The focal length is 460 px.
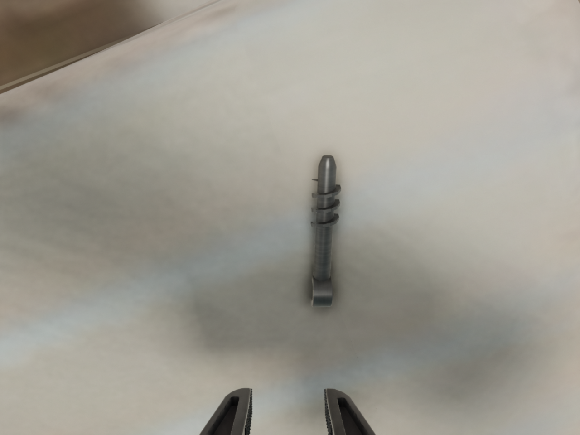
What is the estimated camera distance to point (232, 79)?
0.166 m

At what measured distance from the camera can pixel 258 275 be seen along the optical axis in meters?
0.191

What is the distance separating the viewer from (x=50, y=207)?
0.582ft

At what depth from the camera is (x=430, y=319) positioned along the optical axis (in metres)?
0.203

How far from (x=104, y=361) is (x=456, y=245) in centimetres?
16.2

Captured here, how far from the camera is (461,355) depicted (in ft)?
0.695

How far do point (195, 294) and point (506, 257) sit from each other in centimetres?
13.2

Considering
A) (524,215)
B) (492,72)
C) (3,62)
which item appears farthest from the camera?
(3,62)

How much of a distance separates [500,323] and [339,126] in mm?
117

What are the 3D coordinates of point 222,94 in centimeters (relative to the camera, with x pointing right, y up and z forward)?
(-2.4, 4.5, 16.6)

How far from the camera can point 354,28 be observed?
163mm

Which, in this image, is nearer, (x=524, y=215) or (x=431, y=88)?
(x=431, y=88)

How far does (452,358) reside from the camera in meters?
0.212

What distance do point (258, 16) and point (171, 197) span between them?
76 mm

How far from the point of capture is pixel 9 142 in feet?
0.574

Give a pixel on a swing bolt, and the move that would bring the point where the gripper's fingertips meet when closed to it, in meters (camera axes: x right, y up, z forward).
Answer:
(325, 223), offset (0.014, 0.063, 0.014)

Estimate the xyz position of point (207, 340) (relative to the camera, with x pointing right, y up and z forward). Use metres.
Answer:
(-0.037, -0.055, 0.203)

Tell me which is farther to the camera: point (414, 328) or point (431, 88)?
point (414, 328)
